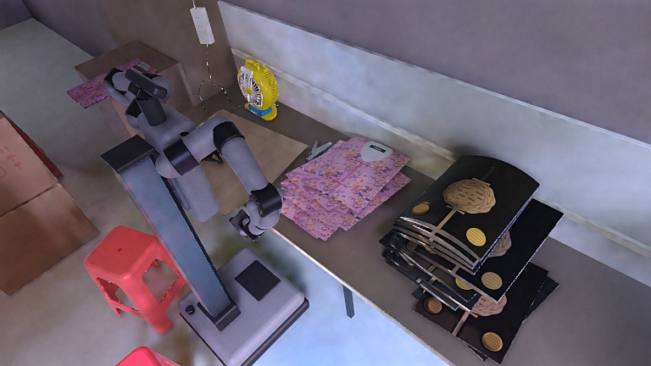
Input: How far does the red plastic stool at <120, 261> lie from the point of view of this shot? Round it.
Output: Somewhere near 191cm.
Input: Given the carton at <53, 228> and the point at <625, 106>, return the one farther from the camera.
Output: The carton at <53, 228>.
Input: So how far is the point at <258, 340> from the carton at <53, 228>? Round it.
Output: Close to 150cm.
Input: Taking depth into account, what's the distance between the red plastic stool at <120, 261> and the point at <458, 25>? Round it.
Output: It comes to 175cm.
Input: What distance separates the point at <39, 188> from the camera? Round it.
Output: Close to 226cm.
